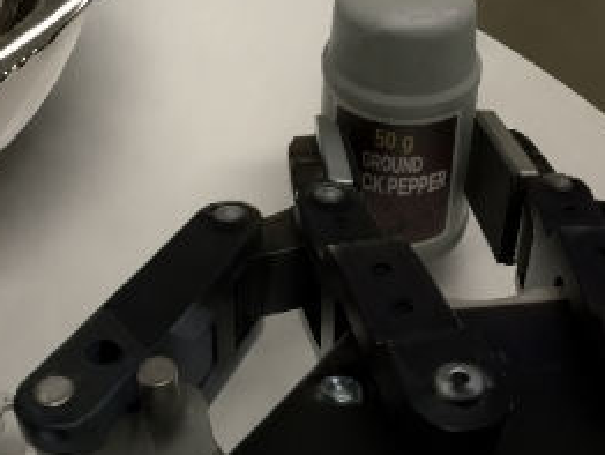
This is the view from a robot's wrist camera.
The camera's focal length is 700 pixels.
> Work out whether point (x=128, y=81) or point (x=142, y=317) is the more distant one.
Point (x=128, y=81) is the more distant one.
> What's the spatial distance between point (x=241, y=403) and point (x=128, y=81), in inches?
It comes to 4.6 inches.
> How far does point (x=250, y=190) lie from the point of view of this shot, in inches?
Approximately 8.2 inches.
> Depth to point (x=236, y=289), please. (in inches)
It's about 4.8 inches away.
> In the actual world, point (x=275, y=241) is how far from point (x=250, y=190), in inches?
It's about 3.4 inches.
> If I drew a straight line from point (x=236, y=289) to point (x=292, y=172), how long would it be, in inches?
About 1.4 inches apart.
